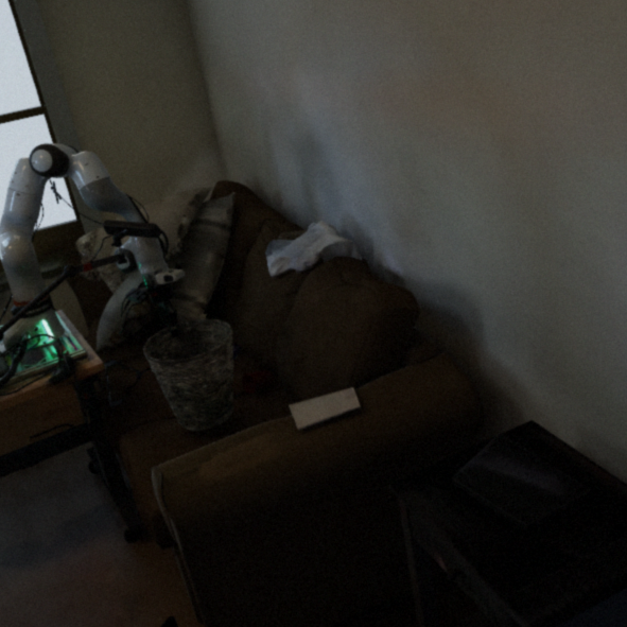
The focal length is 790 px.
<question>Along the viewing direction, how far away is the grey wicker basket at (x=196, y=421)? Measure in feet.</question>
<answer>Approximately 8.1 ft.</answer>
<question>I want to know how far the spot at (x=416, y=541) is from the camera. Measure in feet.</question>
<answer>Approximately 6.1 ft.</answer>
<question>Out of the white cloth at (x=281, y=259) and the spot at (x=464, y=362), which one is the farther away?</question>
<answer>The white cloth at (x=281, y=259).</answer>
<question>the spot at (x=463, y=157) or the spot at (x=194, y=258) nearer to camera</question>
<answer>The spot at (x=463, y=157).</answer>
